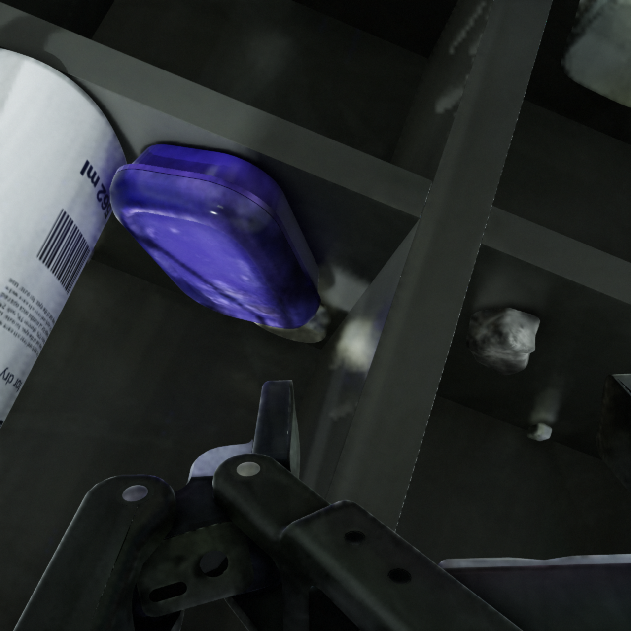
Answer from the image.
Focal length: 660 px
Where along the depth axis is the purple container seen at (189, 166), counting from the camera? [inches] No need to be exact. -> 9
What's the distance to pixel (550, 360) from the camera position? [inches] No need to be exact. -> 12
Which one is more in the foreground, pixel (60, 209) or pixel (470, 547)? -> pixel (60, 209)
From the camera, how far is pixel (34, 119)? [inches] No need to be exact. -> 9
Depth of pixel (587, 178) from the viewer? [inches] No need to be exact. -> 20
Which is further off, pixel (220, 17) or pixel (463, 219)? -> pixel (220, 17)
